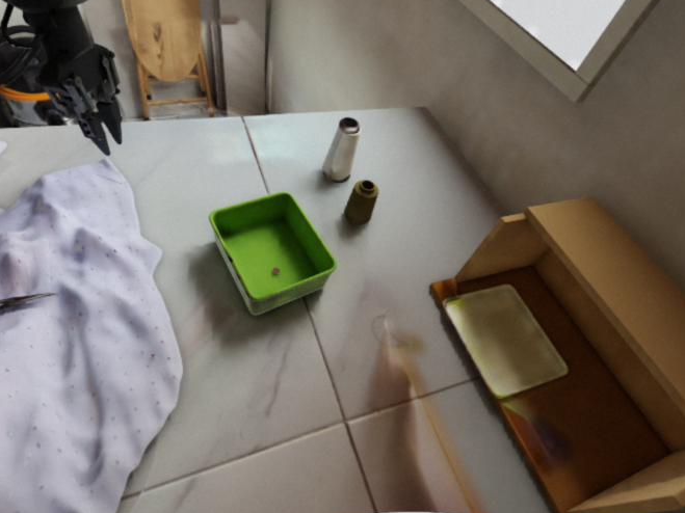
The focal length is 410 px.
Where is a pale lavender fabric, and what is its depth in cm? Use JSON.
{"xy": [35, 421], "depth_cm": 37.6}
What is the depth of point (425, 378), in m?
0.51
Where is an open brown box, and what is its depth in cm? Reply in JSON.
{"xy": [588, 429], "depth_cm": 49.2}
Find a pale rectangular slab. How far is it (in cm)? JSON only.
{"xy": [502, 354], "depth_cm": 53.3}
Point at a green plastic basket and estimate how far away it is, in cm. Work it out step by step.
Position in the image: (252, 222)
Opposite edges: (250, 199), (298, 297)
Span in pixels = √((298 - 250)² + (297 - 199)²) = 109 px
True span ≈ 15.3 cm
Depth = focal length × true span / span in pixels = 410 × 15.3 / 109 = 57.6 cm
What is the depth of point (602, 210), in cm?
52.7
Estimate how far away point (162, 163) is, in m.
0.65
